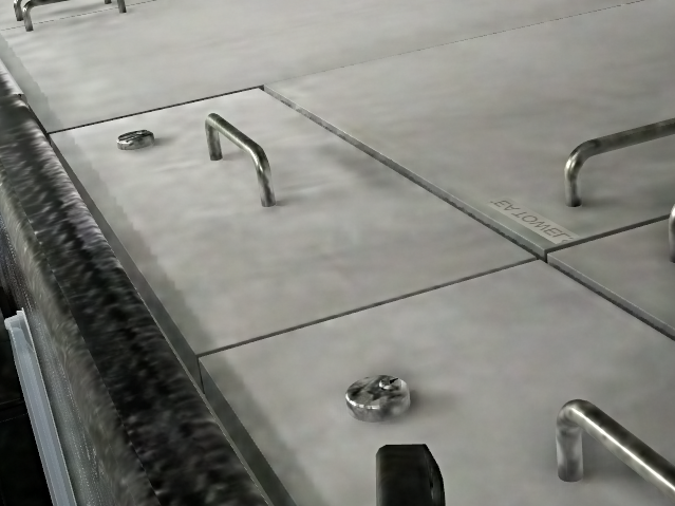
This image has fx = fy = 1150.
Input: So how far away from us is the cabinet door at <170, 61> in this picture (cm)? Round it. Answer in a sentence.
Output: From where the picture was taken, the cabinet door at <170, 61> is about 98 centimetres away.
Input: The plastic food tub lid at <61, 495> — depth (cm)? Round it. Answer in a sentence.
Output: Measured from the camera, the plastic food tub lid at <61, 495> is 65 centimetres away.
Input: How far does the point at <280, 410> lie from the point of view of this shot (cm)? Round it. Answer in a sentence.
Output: The camera is separated from the point at <280, 410> by 41 centimetres.
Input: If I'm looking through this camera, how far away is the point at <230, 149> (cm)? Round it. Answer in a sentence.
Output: The scene depth at the point at <230, 149> is 72 centimetres.
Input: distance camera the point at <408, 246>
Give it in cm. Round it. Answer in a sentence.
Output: The estimated depth of the point at <408, 246> from the camera is 54 centimetres.
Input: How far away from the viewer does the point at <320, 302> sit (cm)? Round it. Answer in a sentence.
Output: The point at <320, 302> has a depth from the camera of 49 centimetres.
